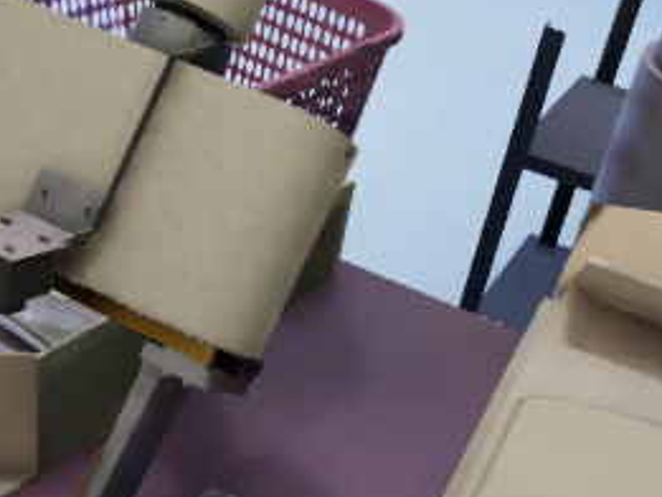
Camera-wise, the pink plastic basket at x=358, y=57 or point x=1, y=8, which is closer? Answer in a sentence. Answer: It's point x=1, y=8.
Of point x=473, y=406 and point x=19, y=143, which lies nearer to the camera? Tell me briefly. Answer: Point x=19, y=143, it seems.
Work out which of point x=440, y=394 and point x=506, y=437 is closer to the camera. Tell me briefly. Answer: Point x=506, y=437, I think.
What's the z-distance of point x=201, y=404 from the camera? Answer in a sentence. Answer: It's 69.0 cm away.
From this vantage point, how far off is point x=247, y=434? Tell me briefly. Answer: Roughly 67.2 cm from the viewpoint.
